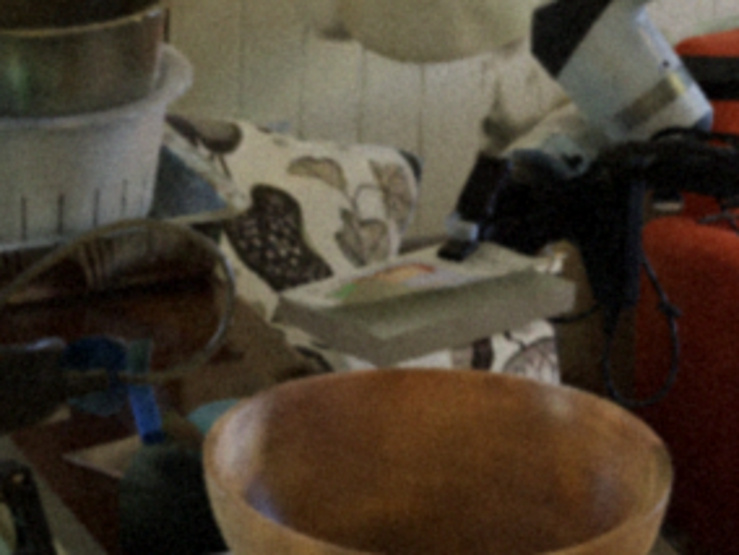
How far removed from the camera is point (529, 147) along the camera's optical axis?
245.9 centimetres

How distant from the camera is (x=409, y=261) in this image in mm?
2310

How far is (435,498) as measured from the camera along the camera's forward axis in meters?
1.918

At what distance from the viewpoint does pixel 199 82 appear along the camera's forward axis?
3.495 m

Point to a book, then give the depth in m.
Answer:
[477, 287], 2.279 m

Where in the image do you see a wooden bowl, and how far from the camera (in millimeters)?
(417, 527), 1912 millimeters

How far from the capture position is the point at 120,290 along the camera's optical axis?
2.362 meters

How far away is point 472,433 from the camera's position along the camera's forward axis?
1918 mm

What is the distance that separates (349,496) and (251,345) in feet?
1.257

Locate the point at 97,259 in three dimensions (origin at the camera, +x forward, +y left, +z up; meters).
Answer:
(2.334, 0.213, 0.014)

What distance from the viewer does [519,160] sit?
245.4cm

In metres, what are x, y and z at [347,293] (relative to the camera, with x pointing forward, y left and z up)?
(2.250, 0.017, -0.012)

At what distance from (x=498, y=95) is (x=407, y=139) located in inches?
5.20

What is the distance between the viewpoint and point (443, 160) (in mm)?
3682
